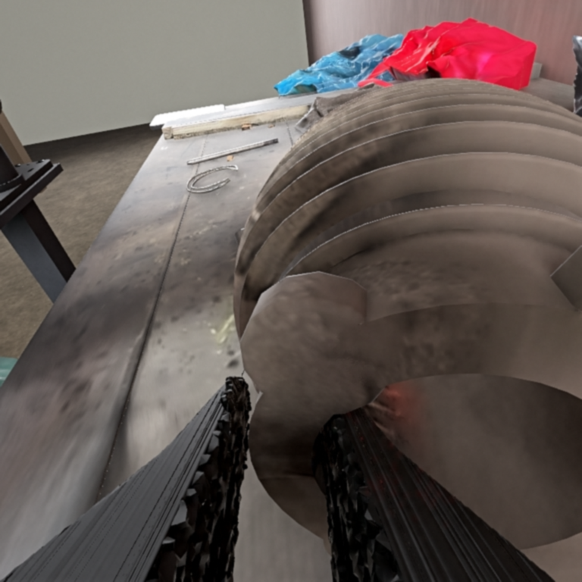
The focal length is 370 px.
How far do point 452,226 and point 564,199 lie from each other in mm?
25

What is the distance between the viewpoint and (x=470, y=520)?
0.147ft

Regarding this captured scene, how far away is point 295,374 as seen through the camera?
68 mm

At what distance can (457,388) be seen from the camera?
5.13 inches

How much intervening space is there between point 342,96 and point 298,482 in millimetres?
575

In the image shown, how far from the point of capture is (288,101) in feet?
2.09

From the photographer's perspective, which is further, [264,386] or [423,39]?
[423,39]

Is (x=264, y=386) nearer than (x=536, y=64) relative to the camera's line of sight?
Yes

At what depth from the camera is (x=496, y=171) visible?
76 millimetres

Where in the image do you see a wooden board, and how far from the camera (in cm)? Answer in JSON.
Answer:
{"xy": [195, 125], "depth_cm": 60.7}

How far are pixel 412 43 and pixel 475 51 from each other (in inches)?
4.72

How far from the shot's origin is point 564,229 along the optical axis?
0.235 feet

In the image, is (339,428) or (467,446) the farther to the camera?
(467,446)

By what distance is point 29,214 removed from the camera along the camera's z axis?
21.45 inches

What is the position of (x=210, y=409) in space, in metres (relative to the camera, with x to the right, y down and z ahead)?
(-0.016, 0.024, 0.075)

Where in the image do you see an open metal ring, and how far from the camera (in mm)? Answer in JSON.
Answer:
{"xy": [213, 170], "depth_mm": 477}

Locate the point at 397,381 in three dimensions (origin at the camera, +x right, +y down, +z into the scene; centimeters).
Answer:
(1.8, 1.6, 6.5)

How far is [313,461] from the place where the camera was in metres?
0.09

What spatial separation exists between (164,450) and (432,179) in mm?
73
